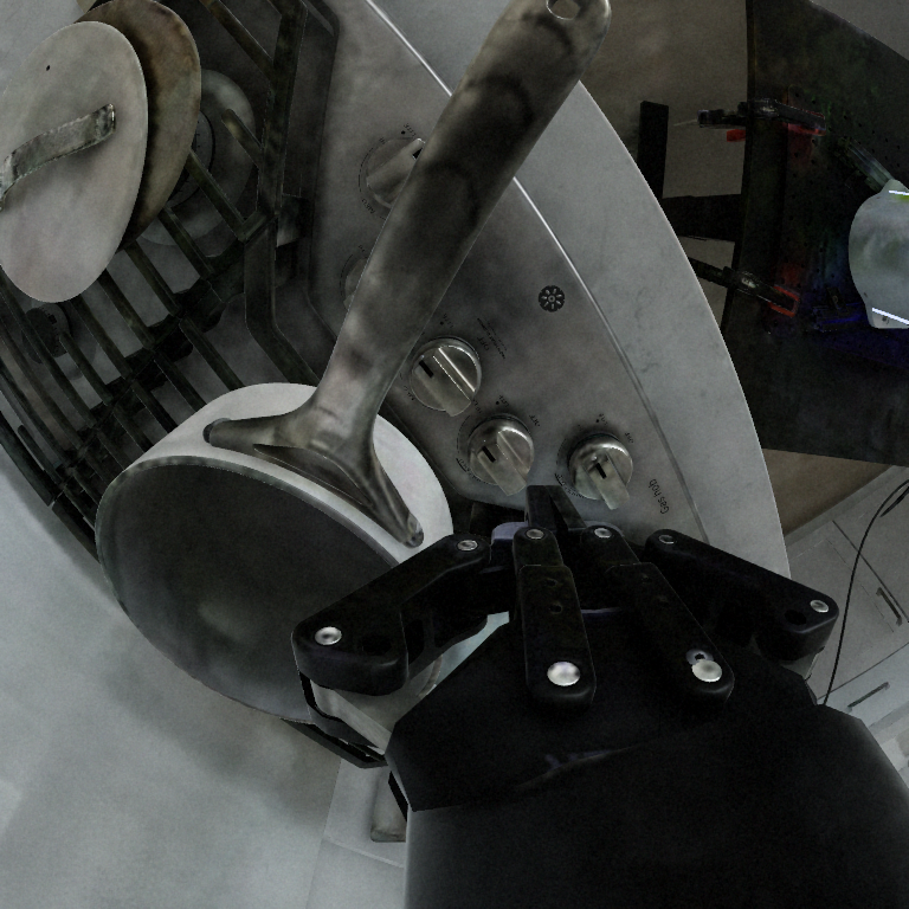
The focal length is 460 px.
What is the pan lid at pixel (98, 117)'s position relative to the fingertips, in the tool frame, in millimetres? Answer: The move is 240 mm to the left, 206 mm up and 59 mm forward.
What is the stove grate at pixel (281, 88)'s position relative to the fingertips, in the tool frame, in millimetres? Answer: The move is 125 mm to the left, 198 mm up and 77 mm forward.
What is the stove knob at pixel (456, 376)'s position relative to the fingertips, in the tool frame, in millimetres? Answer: The move is 33 mm to the left, 31 mm up and 102 mm forward.
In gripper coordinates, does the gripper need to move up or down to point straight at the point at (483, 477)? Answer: To aim directly at the point at (483, 477), the end effector must shift, in its own frame, down.
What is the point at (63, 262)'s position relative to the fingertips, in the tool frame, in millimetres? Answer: The move is 293 mm to the left, 126 mm up and 84 mm forward.
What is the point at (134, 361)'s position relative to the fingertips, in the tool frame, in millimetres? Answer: The move is 262 mm to the left, 48 mm up and 120 mm forward.
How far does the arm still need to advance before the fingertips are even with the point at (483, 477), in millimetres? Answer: Approximately 119 mm.
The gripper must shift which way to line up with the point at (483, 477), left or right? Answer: Looks like left.
